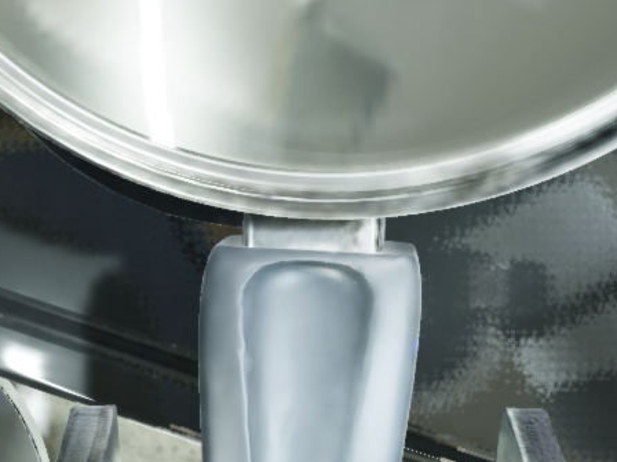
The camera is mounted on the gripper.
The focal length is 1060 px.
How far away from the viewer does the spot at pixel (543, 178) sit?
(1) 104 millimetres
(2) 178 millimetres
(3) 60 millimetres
(2) 178 millimetres
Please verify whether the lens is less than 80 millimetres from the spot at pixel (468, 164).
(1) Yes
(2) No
(2) No
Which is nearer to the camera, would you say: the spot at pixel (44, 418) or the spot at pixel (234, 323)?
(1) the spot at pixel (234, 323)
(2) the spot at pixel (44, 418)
(1) the spot at pixel (234, 323)
